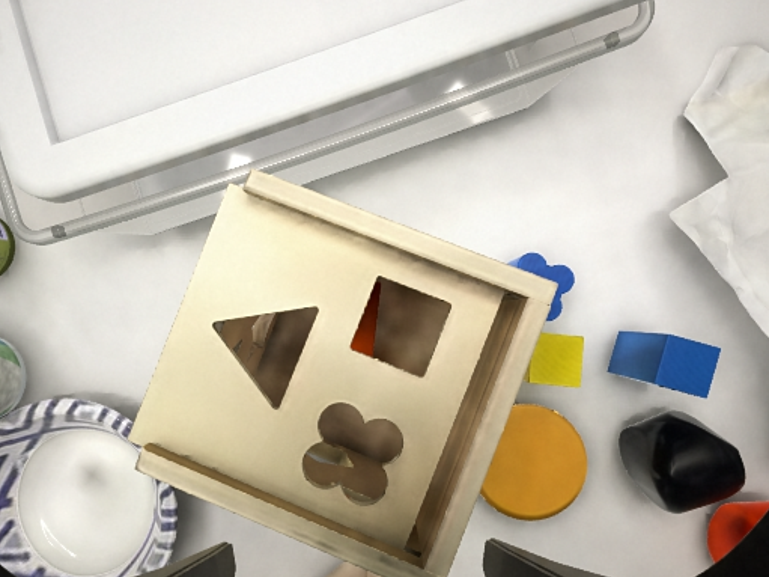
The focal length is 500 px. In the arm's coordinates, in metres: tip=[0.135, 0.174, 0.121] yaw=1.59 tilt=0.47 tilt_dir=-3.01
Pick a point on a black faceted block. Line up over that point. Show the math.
Black faceted block: pixel (691, 457)
Where the gripper would land: (371, 422)
Gap right in the image: about 0.184 m
Gap up in the image: about -0.012 m
Image right, in the arm's axes = (cos(yaw), sin(yaw)) = (cos(1.59), sin(1.59)) = (-0.019, 1.000)
Image up, in the arm's axes = (-sin(yaw), cos(yaw)) = (-1.000, -0.019)
Move = gap right * image right + gap up * image up = 0.184 * (-0.019, 1.000) + (-0.012) * (-1.000, -0.019) = (0.009, 0.184) m
Target = tip + move = (0.135, 0.174) + (0.009, 0.184) = (0.144, 0.358) m
Distance to move = sqrt(0.009^2 + 0.184^2) = 0.184 m
Lined up before the move (within 0.02 m)? 0.184 >= 0.02, so no
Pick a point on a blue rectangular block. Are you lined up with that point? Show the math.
Blue rectangular block: pixel (640, 357)
Where the gripper would land: (371, 422)
Gap right in the image: about 0.163 m
Gap up in the image: about 0.044 m
Image right, in the arm's axes = (cos(yaw), sin(yaw)) = (cos(1.59), sin(1.59)) = (-0.019, 1.000)
Image up, in the arm's axes = (-sin(yaw), cos(yaw)) = (-1.000, -0.019)
Move = gap right * image right + gap up * image up = 0.163 * (-0.019, 1.000) + 0.044 * (-1.000, -0.019) = (-0.047, 0.162) m
Target = tip + move = (0.135, 0.174) + (-0.047, 0.162) = (0.088, 0.336) m
Distance to move = sqrt((-0.047)^2 + 0.162^2) = 0.169 m
Lined up (within 0.02 m)? 0.169 >= 0.02, so no
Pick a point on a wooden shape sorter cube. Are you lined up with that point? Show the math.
Wooden shape sorter cube: pixel (298, 286)
Where the gripper would land: (371, 422)
Gap right in the image: about -0.028 m
Gap up in the image: about 0.084 m
Image right, in the arm's axes = (cos(yaw), sin(yaw)) = (cos(1.59), sin(1.59)) = (-0.019, 1.000)
Image up, in the arm's axes = (-sin(yaw), cos(yaw)) = (-1.000, -0.019)
Move = gap right * image right + gap up * image up = -0.028 * (-0.019, 1.000) + 0.084 * (-1.000, -0.019) = (-0.083, -0.030) m
Target = tip + move = (0.135, 0.174) + (-0.083, -0.030) = (0.052, 0.144) m
Distance to move = sqrt((-0.083)^2 + (-0.030)^2) = 0.088 m
Lined up (within 0.02 m)? 0.088 >= 0.02, so no
